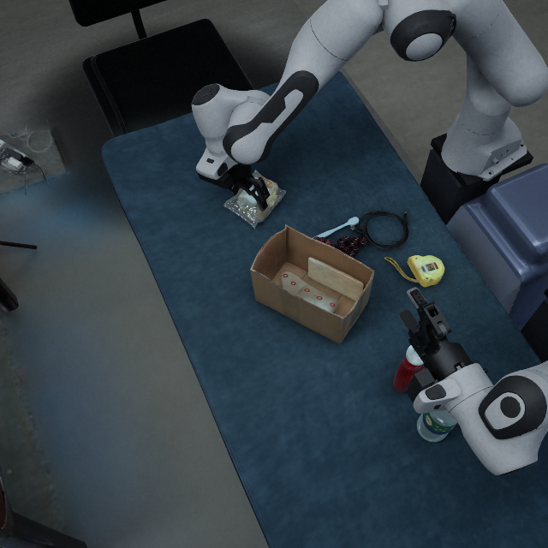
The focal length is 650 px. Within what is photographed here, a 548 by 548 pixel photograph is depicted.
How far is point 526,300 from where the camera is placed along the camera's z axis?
1755 millimetres

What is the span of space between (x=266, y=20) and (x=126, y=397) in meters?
1.915

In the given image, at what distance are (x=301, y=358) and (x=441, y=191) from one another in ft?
2.148

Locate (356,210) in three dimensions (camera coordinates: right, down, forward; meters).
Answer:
(0.210, -0.162, 1.656)

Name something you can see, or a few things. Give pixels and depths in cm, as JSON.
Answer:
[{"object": "cardboard box", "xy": [285, 247], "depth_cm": 151.8}, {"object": "yellow tape measure", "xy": [433, 271], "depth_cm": 152.7}, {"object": "beige slab", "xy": [324, 272], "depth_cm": 148.7}, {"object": "cable", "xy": [406, 227], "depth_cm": 161.9}]

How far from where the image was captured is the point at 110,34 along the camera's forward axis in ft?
10.095

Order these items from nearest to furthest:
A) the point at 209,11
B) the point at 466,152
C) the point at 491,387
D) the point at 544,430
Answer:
the point at 544,430
the point at 491,387
the point at 466,152
the point at 209,11

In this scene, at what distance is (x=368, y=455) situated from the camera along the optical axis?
1360 millimetres

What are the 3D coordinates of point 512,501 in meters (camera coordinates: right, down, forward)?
(0.479, 0.457, 1.307)

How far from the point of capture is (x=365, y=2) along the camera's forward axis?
3.806 feet

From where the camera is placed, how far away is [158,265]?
1.590 meters

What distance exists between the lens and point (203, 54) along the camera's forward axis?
2352mm

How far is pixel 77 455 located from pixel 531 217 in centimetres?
156.0

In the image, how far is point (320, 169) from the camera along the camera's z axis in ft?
5.648

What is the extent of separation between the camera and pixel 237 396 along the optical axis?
1.427m

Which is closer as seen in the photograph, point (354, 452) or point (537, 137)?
point (354, 452)

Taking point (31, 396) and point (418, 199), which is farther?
point (31, 396)

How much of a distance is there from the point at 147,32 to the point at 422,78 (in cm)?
130.0
